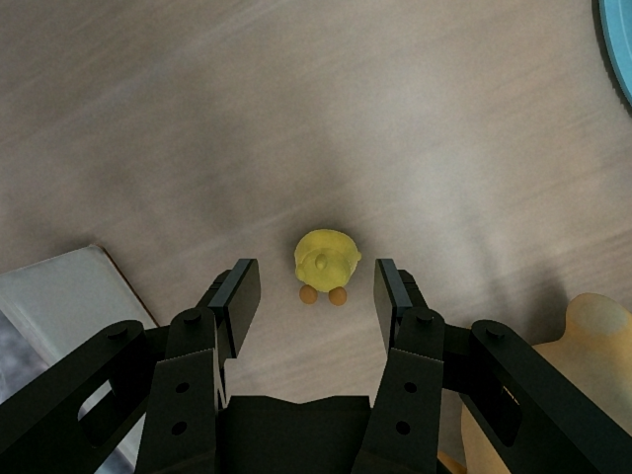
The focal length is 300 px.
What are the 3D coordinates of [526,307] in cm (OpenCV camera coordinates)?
(12.6, 4.2, 17.0)

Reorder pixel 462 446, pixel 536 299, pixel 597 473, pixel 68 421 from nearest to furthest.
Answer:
1. pixel 597 473
2. pixel 68 421
3. pixel 536 299
4. pixel 462 446

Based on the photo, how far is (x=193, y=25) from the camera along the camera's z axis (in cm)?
14.8

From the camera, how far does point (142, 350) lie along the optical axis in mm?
87

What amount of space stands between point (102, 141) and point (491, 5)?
0.206 m

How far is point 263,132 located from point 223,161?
0.027 metres

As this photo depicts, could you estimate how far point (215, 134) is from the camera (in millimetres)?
160

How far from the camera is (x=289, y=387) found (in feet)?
0.645

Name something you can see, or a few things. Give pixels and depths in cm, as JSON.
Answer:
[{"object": "small yellow toy", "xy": [322, 256], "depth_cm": 14.0}]

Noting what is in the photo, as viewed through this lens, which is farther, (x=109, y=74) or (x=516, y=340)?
(x=109, y=74)

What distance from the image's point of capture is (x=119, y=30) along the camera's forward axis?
0.497ft

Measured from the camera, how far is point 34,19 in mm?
154

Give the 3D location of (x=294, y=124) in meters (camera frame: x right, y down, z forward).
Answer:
(-0.010, -0.058, 0.155)

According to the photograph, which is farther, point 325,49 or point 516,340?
point 325,49

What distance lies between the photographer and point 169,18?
148mm

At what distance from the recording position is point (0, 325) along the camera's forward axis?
152 millimetres

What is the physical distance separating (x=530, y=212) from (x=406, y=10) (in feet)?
0.398

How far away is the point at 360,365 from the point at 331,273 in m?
0.084
